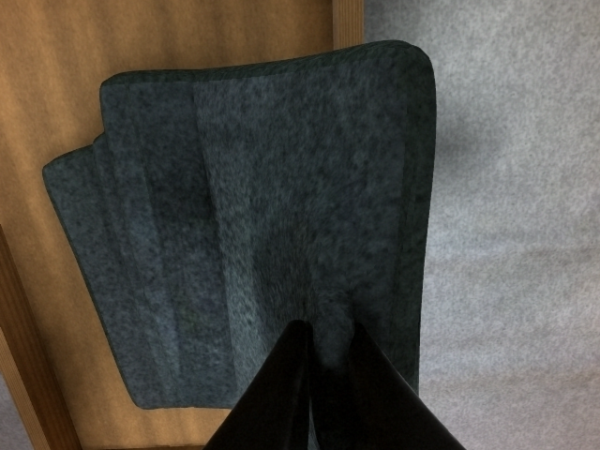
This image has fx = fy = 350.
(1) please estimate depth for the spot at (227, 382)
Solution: ~6.1 inches
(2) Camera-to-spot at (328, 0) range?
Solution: ~4.8 inches
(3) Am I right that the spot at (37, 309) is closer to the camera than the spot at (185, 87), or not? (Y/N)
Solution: N
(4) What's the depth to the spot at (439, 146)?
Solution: ~5.8 inches
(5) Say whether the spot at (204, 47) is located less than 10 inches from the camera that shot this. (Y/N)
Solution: Y
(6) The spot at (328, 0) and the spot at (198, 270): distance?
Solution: ~4.3 inches
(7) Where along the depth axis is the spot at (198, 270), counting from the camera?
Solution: ~5.5 inches
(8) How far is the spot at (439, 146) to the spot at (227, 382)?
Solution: ~5.4 inches
